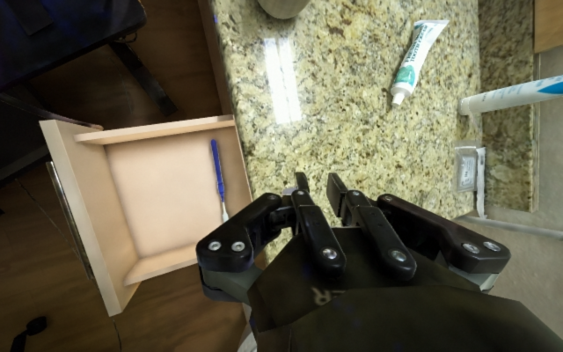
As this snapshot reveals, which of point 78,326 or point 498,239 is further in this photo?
point 78,326

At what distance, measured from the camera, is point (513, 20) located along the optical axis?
1.248 ft

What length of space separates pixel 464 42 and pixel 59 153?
2.472 ft

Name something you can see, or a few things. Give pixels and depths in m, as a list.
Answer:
- clear flat plastic packet [463, 179]: 0.448 m
- long white sachet [481, 157]: 0.454 m

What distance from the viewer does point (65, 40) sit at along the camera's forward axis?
315mm

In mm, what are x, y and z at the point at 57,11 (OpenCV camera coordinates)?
(-351, -257, 309)

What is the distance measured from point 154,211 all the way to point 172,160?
4.30 inches

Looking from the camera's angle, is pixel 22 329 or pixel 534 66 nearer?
pixel 534 66

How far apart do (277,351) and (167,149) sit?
1.402ft

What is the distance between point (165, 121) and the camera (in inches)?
38.90

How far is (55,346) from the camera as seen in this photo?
93.5 cm

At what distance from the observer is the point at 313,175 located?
340mm

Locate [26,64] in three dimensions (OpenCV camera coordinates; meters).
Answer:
(-0.393, -0.172, 0.304)

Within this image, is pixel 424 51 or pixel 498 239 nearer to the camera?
pixel 424 51

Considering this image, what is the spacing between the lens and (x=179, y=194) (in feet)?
1.34

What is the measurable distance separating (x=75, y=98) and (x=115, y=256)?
3.186 feet

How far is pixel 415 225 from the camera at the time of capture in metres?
0.11

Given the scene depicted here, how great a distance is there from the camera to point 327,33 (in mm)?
325
